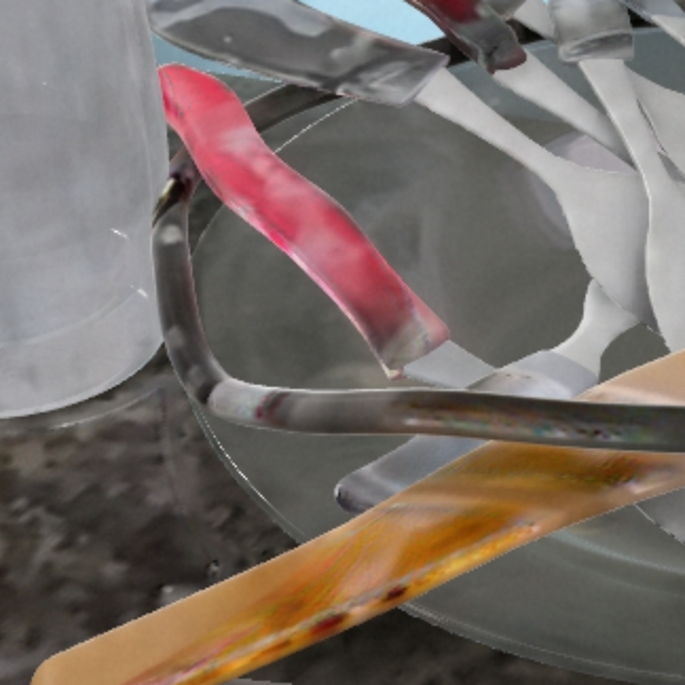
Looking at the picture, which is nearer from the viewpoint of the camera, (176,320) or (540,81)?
(176,320)

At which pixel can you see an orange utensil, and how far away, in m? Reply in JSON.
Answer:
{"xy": [362, 569], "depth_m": 0.321}

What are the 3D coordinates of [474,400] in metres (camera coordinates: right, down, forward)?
(0.020, 0.009, 0.321)

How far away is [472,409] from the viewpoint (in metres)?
0.32

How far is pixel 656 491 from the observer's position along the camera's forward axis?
0.33m

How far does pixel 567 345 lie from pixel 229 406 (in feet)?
0.25

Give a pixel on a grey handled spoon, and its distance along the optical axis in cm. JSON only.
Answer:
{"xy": [322, 60], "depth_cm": 45.9}

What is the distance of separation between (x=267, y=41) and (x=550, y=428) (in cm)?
17.5

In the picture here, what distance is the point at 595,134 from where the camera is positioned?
45.1cm

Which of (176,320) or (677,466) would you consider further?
(176,320)

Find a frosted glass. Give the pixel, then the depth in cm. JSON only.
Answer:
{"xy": [17, 136], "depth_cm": 38.7}

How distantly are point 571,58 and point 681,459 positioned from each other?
148mm

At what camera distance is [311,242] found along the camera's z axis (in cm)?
40.5

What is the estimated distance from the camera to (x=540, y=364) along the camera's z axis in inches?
15.09

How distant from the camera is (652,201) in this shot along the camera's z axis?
0.43 meters

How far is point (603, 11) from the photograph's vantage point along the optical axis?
474 millimetres

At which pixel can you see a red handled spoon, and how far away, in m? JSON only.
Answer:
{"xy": [223, 153], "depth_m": 0.420}

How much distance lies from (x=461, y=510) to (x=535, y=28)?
0.17 meters

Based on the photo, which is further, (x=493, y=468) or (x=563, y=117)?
(x=563, y=117)

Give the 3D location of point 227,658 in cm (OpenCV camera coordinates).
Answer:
(-1.7, 4.6, 31.0)

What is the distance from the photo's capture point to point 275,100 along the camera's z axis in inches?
17.83
